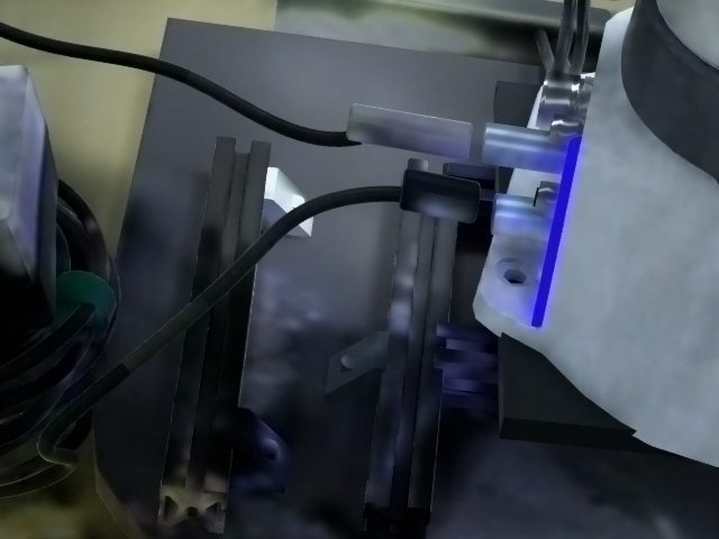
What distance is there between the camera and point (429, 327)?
823 millimetres

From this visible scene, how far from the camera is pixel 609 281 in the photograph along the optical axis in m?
0.77

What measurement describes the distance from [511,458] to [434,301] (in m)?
0.07

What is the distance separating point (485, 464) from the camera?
0.80 meters

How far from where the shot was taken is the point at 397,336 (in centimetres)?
81.8

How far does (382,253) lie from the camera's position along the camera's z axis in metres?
0.88

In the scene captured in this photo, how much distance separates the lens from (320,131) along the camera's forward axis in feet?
2.64

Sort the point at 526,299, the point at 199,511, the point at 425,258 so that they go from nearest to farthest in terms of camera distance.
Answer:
the point at 199,511, the point at 526,299, the point at 425,258

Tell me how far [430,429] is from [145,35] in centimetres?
30.0

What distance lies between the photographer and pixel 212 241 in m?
0.85

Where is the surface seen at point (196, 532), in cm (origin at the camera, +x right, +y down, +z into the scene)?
(-5.5, 8.8, 76.1)

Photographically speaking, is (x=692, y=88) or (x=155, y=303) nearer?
(x=692, y=88)

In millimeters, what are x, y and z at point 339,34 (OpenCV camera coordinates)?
(-9, -103, 996)

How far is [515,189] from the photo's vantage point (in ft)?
2.82

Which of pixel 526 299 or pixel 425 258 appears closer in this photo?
pixel 526 299

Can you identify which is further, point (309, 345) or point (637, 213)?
point (309, 345)

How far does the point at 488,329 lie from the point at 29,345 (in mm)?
164

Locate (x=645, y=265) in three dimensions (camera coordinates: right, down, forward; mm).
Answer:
(95, -1, 752)

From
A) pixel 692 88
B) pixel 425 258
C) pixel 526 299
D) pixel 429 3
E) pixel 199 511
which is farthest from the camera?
pixel 429 3

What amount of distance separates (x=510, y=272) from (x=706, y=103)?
14.3 cm

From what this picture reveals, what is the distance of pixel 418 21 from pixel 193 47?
0.324 ft

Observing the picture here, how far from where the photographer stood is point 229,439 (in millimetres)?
768

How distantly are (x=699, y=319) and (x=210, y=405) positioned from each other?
6.77 inches
